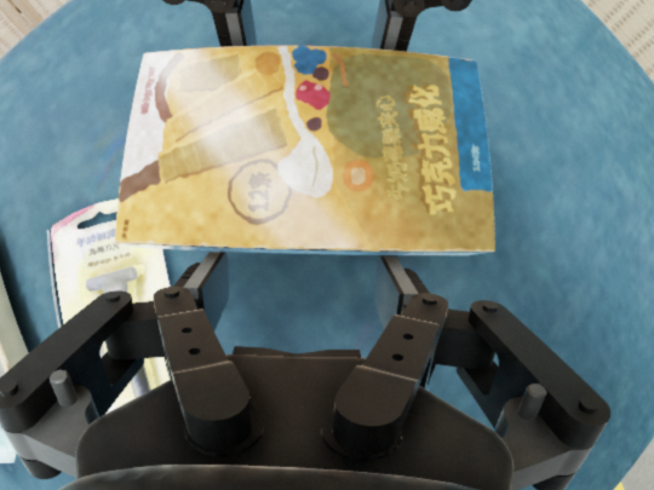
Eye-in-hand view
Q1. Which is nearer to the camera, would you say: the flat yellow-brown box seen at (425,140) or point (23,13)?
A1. The flat yellow-brown box seen at (425,140) is the nearer one.

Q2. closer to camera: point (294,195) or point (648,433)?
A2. Point (294,195) is closer to the camera.

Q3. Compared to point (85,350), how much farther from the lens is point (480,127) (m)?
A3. I'd say 0.064 m.

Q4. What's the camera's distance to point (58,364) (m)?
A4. Around 0.069 m.

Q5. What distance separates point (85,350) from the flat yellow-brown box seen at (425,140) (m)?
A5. They're about 0.136 m apart.

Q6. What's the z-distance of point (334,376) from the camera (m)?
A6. 0.079 m or so.

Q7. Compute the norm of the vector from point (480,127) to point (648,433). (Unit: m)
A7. Roughly 0.343 m in a straight line.

